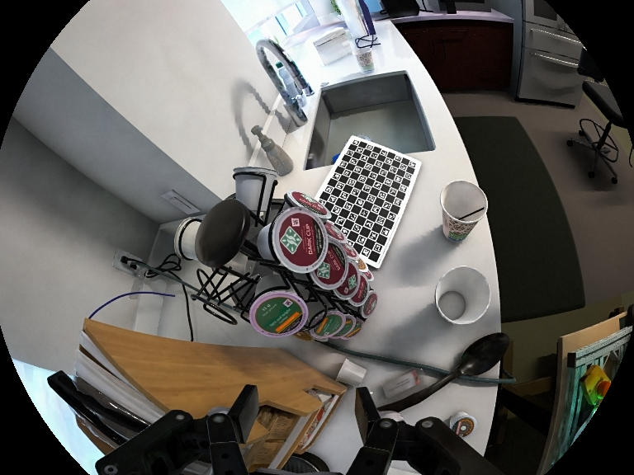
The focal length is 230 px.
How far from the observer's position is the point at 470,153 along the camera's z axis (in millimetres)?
1361

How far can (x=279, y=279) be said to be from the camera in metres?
0.203

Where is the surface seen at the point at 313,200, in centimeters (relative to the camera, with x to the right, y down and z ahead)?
(-0.4, -3.8, 23.1)

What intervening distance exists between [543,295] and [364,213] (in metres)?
1.299

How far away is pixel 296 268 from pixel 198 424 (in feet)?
0.396

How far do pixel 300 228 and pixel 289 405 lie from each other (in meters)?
0.223

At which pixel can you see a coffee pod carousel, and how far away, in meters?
(227,223), 0.181 meters

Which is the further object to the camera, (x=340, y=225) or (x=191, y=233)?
(x=340, y=225)

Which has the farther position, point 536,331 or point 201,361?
point 536,331

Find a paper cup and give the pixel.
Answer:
[454,195]

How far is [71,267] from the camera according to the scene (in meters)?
0.398

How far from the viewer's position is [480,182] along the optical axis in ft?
4.090

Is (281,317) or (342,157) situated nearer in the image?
(281,317)

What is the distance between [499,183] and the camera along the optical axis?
1.180m

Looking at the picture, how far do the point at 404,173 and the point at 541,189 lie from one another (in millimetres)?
1469

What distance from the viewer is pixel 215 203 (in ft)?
1.819

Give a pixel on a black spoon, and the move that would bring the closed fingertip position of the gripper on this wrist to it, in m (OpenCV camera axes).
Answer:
[489,345], offset (0.319, 0.092, 0.170)

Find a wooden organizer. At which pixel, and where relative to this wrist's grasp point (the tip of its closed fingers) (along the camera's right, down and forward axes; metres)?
[174, 386], offset (-0.127, 0.037, 0.028)

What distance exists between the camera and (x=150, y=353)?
0.174 metres

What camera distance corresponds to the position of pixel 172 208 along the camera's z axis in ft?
1.988

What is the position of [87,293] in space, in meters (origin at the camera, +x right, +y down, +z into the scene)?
(-0.734, 0.181, 0.443)
